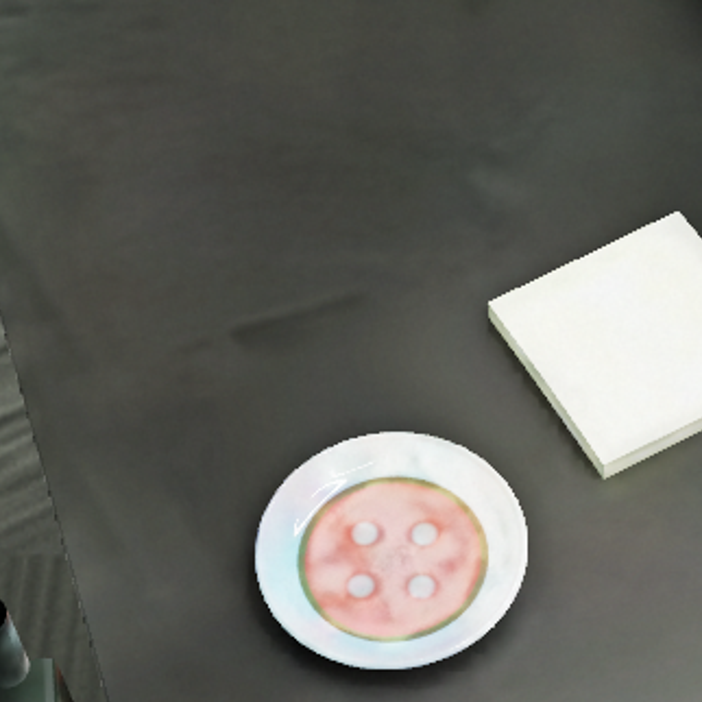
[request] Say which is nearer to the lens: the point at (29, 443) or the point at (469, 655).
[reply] the point at (469, 655)
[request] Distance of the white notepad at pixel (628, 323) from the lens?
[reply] 81.5cm
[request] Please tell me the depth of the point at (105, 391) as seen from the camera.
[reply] 83.1cm
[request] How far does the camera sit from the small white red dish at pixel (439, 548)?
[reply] 77.7cm
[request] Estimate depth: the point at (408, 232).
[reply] 86.0cm
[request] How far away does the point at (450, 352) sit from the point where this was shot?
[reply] 82.8cm
